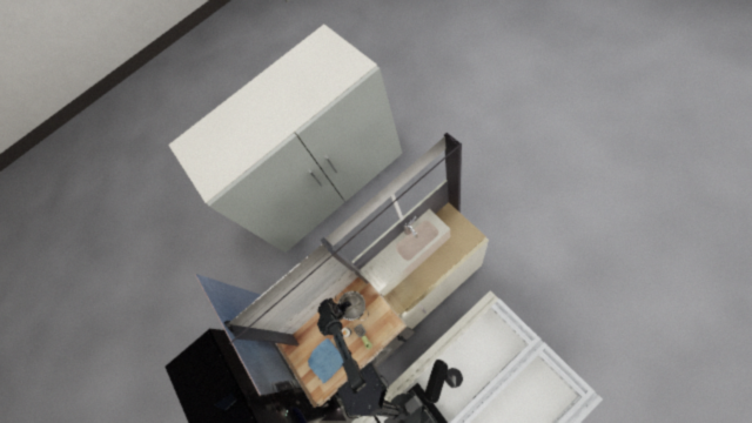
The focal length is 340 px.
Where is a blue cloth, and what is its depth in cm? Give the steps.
Location: (326, 354)
Edges: (314, 348), (335, 372)
Apparent size = √((335 - 314)² + (372 - 348)²) = 32 px
True size ≈ 10.7 cm
Distance from the camera = focal length × true size / apparent size = 340 × 10.7 / 32 = 113.7 cm
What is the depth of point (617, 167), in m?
1.73
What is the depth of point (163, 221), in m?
2.22
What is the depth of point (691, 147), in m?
1.69
